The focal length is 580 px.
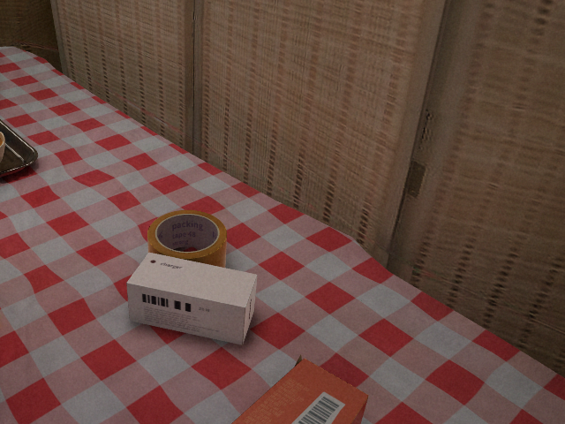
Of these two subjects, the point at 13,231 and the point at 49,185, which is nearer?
the point at 13,231

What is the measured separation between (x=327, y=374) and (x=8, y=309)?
0.393 m

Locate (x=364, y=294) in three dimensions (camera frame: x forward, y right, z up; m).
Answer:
(0.778, 0.109, -0.110)

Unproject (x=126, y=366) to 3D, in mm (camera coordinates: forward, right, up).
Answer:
(647, -173, -171)

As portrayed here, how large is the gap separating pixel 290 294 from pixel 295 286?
1.7cm

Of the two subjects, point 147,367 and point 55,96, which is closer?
point 147,367

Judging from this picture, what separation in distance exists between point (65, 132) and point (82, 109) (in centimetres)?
9.9

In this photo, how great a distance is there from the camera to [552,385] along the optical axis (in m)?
0.681

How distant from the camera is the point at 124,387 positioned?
62.4cm

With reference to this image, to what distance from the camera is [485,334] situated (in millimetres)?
739

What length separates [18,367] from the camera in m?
0.631

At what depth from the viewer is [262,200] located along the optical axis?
3.064 ft

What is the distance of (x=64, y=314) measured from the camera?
0.699 metres

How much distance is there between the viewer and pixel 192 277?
0.682 metres

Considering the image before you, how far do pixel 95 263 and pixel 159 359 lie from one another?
0.190 meters

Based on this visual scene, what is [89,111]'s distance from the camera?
1125mm

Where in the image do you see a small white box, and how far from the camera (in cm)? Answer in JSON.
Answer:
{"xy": [201, 288], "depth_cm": 66.9}

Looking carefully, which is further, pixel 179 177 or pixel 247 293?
pixel 179 177
